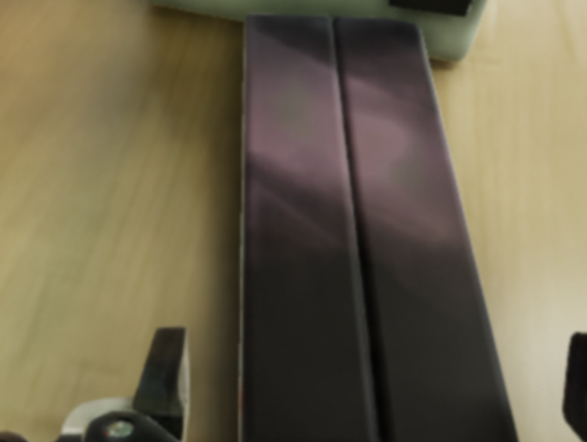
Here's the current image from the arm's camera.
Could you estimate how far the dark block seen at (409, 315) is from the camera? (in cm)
~17.9cm
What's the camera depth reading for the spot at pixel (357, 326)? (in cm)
~17.6cm
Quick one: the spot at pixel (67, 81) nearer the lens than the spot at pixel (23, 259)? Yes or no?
no
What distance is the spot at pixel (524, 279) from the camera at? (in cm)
~20.7cm
